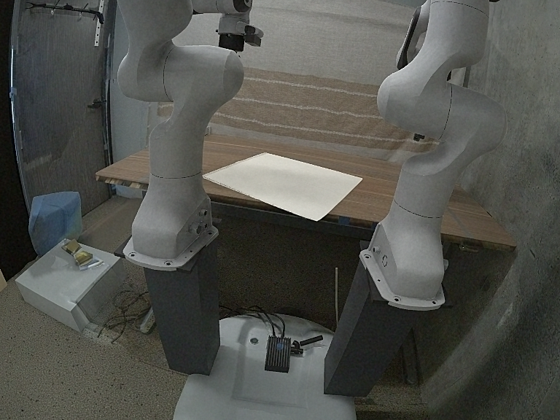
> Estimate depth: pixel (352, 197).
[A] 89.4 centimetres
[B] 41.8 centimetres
[A] 89.4 centimetres
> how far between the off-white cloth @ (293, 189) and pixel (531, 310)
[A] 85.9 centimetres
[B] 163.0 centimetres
[A] 85.9 centimetres
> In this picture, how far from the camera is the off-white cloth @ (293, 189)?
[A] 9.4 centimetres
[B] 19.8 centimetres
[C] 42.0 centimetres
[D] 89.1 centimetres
[D] 89.1 centimetres
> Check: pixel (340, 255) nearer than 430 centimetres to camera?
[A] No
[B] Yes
[B] Yes
